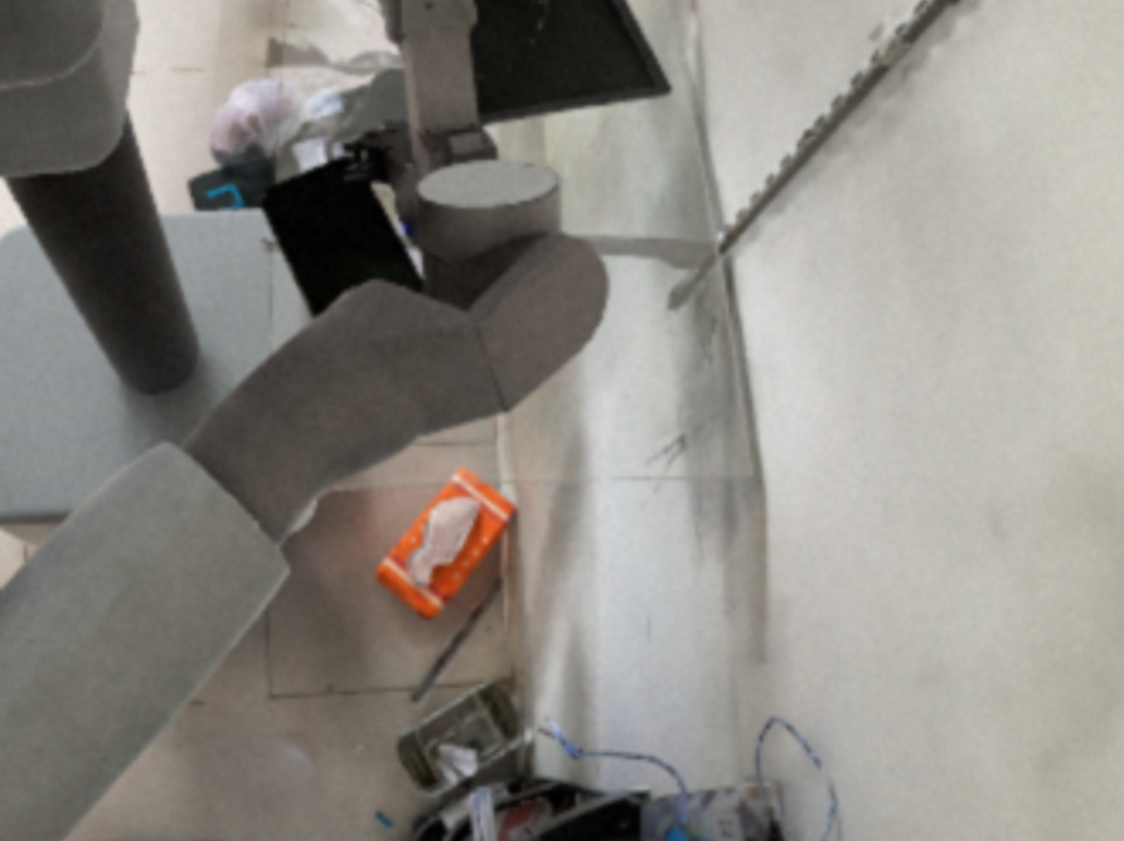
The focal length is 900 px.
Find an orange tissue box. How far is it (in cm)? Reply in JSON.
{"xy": [454, 546], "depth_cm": 140.3}
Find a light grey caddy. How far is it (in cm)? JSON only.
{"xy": [488, 733], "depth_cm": 144.1}
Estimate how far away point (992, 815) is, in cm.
42.1
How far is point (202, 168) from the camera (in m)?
1.53
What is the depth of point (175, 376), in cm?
117.0
